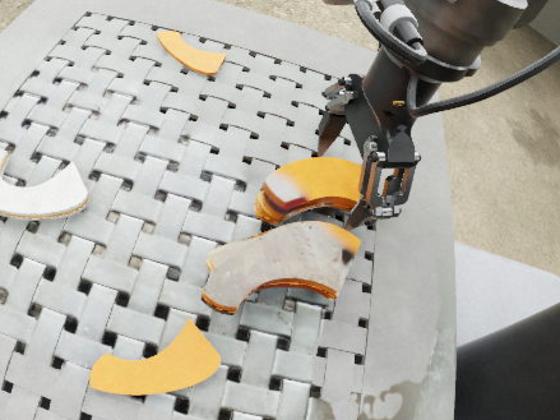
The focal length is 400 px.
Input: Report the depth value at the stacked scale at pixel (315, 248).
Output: About 311mm
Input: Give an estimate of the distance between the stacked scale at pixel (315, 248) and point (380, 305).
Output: About 92mm
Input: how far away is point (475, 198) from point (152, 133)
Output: About 890mm
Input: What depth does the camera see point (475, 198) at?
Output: About 993mm
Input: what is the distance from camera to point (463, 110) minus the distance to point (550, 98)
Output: About -281mm
